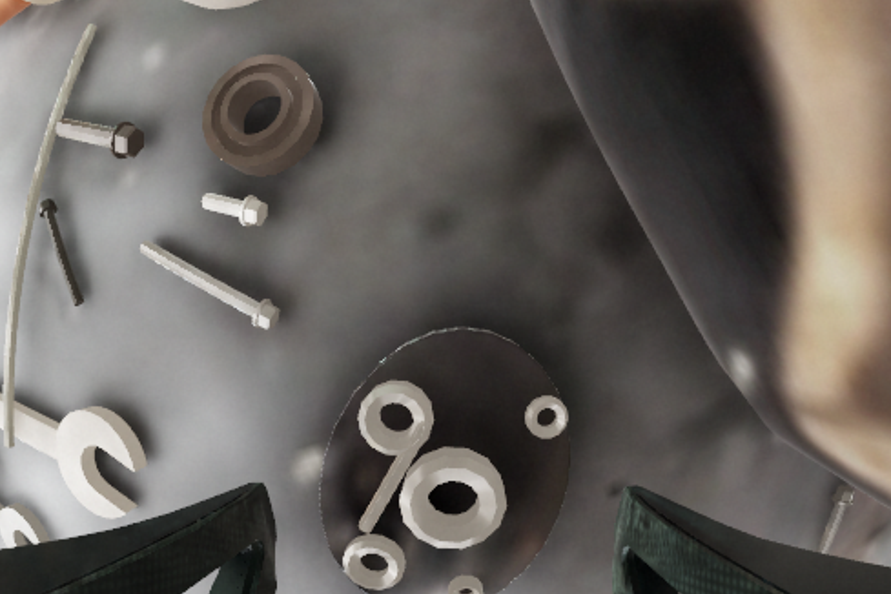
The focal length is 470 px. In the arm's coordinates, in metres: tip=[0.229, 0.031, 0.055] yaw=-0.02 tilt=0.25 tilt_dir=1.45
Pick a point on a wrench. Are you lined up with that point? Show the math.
Wrench: pixel (93, 430)
Where the gripper would land: (439, 495)
Gap right in the image ~ -0.093 m
Gap up in the image ~ 0.005 m
Image right, in the arm's axes = (cos(yaw), sin(yaw)) = (cos(-0.02), sin(-0.02)) = (1.000, -0.020)
Image up, in the arm's axes = (-sin(yaw), cos(yaw)) = (0.020, 1.000)
Move = gap right * image right + gap up * image up = -0.093 * (1.000, -0.020) + 0.005 * (0.020, 1.000) = (-0.093, 0.007) m
Goal = tip + move = (0.229, 0.031) + (-0.093, 0.007) = (0.136, 0.038) m
Length of the move = sqrt((-0.093)**2 + 0.007**2) = 0.093 m
Lined up (within 0.02 m)? 0.093 >= 0.02, so no
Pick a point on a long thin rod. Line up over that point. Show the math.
Long thin rod: pixel (10, 365)
Where the gripper would land: (439, 495)
Gap right in the image ~ -0.130 m
Gap up in the image ~ 0.019 m
Image right, in the arm's axes = (cos(yaw), sin(yaw)) = (cos(-0.02), sin(-0.02)) = (1.000, -0.020)
Image up, in the arm's axes = (-sin(yaw), cos(yaw)) = (0.020, 1.000)
Move = gap right * image right + gap up * image up = -0.130 * (1.000, -0.020) + 0.019 * (0.020, 1.000) = (-0.130, 0.022) m
Goal = tip + move = (0.229, 0.031) + (-0.130, 0.022) = (0.099, 0.053) m
Length of the move = sqrt((-0.130)**2 + 0.022**2) = 0.132 m
Lined up before the move (within 0.02 m)? 0.132 >= 0.02, so no
